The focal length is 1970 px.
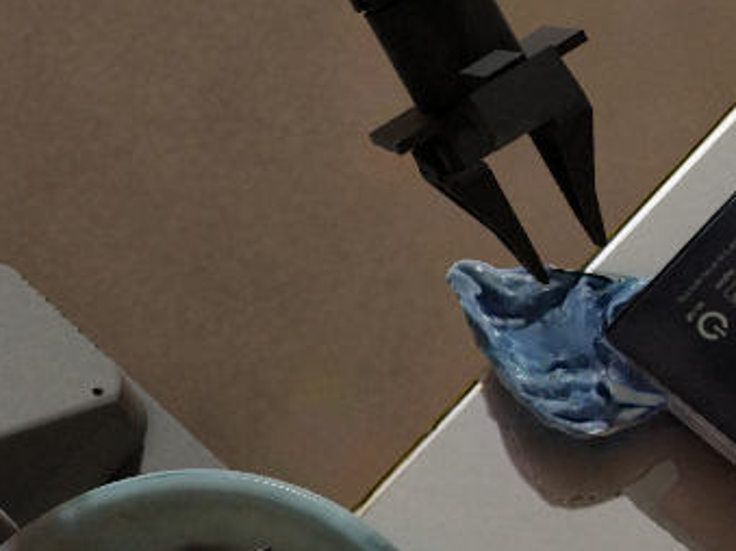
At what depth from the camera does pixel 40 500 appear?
182.8cm

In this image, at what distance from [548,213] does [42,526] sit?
1.144 metres

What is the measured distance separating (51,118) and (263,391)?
44.4 centimetres

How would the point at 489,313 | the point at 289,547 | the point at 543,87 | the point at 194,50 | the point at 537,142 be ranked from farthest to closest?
the point at 194,50 → the point at 489,313 → the point at 289,547 → the point at 537,142 → the point at 543,87

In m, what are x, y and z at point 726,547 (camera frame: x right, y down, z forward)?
(0.226, 0.172, 1.242)

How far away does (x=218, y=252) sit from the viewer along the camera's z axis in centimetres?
226.6

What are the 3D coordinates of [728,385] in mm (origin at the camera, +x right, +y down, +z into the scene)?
(219, 66, 1196)

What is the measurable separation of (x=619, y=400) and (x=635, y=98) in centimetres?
107.3

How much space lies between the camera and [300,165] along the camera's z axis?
2294mm

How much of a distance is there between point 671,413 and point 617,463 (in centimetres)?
4.9

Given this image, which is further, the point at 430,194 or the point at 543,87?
the point at 430,194

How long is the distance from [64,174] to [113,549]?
1.165m

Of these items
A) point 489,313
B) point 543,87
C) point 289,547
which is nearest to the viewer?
point 543,87

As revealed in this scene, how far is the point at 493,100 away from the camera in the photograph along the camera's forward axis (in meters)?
0.839

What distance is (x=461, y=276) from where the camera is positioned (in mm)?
1318

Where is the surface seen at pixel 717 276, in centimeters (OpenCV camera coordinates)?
(21.6, 0.1, 122.3)

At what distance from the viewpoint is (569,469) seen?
127.4 cm

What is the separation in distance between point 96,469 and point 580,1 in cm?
84.5

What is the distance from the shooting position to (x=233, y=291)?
224.5 cm

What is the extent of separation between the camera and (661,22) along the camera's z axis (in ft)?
7.549

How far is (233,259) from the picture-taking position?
2261mm

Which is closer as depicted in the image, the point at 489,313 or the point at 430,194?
the point at 489,313

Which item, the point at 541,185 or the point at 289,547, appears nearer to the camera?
the point at 289,547
